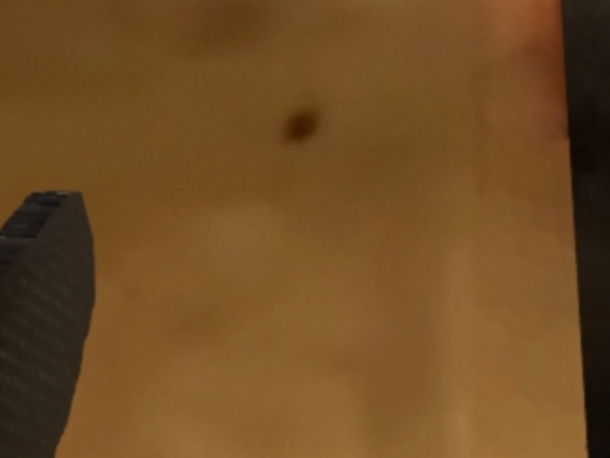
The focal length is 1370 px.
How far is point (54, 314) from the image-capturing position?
115 millimetres

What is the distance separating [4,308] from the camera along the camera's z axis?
0.336ft

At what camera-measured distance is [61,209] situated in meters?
0.121

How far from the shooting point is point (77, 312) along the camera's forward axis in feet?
0.402

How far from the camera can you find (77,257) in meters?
0.124
